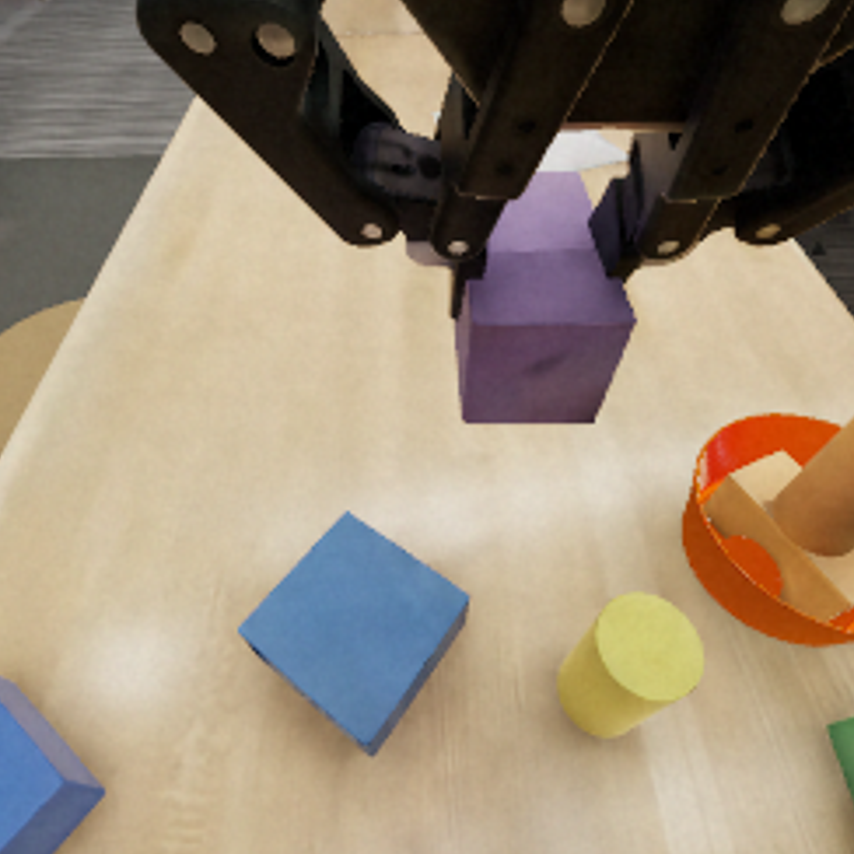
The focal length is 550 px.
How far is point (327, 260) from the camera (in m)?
0.468
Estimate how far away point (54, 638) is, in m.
0.277
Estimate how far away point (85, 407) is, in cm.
37.0
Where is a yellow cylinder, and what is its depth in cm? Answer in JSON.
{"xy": [614, 673], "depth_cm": 19.4}
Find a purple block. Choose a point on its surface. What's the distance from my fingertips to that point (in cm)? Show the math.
Where the fingertips would meet: pixel (522, 289), depth ~ 16.6 cm
Purple block: pixel (540, 344), depth ~ 13.1 cm
Forward = object depth - fingertip depth = 13.1 - 16.6 = -3.5 cm
Right of the fingertips ~ -0.2 cm
Down from the fingertips ~ 2.1 cm
Total distance = sqrt(forward**2 + right**2 + down**2) = sqrt((-3.5)**2 + (-0.2)**2 + 2.1**2) = 4.1 cm
